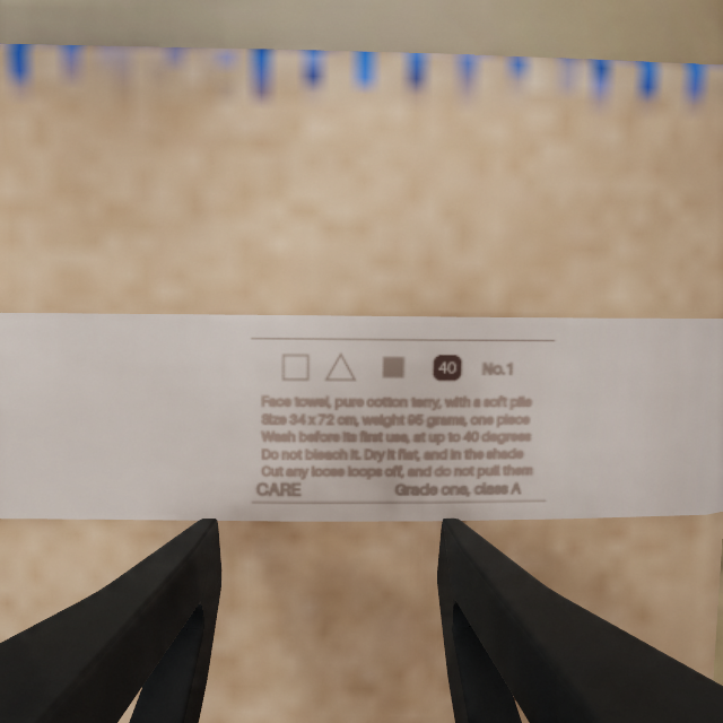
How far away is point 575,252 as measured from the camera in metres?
0.12

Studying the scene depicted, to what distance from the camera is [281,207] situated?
0.384 ft

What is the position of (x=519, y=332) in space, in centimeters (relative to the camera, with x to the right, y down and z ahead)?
(3.1, -0.6, 12.1)

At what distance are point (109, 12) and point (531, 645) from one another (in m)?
0.18

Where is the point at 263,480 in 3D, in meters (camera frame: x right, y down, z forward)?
(-0.019, 0.024, 0.123)

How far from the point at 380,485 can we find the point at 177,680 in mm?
50

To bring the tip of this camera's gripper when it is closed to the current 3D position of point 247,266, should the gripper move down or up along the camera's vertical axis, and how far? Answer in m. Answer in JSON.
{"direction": "up", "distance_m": 0.052}

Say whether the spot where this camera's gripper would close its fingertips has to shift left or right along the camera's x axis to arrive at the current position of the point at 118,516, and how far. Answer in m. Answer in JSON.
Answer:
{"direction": "left", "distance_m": 0.043}

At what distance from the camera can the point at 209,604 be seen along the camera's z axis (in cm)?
10.2

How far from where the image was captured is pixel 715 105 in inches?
4.71

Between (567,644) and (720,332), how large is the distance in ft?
0.29

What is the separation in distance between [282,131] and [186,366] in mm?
48

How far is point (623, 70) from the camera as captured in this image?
4.61 inches

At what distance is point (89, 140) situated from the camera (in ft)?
0.38

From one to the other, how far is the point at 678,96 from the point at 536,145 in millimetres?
29

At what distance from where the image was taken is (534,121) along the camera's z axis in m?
0.12

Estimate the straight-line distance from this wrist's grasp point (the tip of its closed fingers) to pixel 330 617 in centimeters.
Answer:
2.6

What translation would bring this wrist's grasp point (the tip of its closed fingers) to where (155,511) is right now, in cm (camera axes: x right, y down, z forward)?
(-3.6, -0.4, 1.2)

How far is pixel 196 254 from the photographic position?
11.8cm

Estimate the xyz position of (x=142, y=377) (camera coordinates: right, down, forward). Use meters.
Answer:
(-0.042, 0.003, 0.120)

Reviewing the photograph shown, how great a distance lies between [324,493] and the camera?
4.84 inches

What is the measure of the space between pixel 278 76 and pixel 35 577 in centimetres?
11.1
